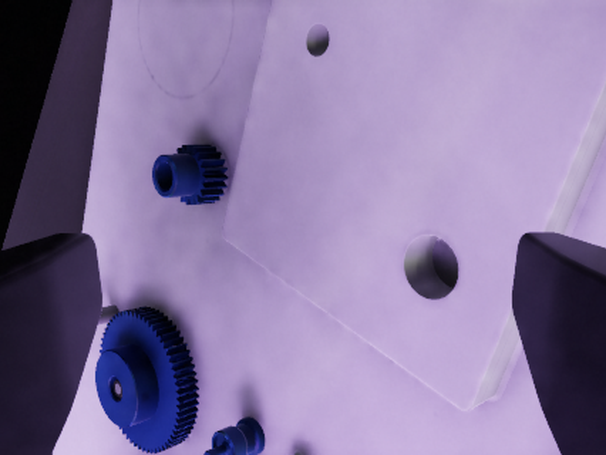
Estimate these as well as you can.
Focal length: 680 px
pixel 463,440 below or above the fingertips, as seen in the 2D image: Below
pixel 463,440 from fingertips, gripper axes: Right 43 mm / down 90 mm / forward 80 mm
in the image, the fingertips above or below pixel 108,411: Above
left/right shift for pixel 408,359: Right 27 mm
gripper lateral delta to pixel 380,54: Right 19 mm
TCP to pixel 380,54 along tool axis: 108 mm
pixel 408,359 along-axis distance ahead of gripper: 82 mm
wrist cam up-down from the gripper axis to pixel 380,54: Up 13 mm
